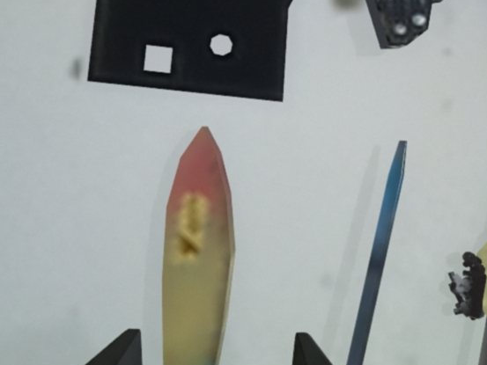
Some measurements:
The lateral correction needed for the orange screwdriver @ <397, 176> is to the right.
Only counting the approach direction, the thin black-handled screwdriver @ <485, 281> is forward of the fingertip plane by 2.3 centimeters.
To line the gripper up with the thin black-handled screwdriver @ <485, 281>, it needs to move 7.7 centimeters to the right.
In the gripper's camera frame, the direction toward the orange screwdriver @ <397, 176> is up.
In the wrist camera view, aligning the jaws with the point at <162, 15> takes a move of 1.7 centimeters to the left and 7.5 centimeters up.
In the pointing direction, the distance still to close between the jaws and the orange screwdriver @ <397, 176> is 2.9 centimeters.
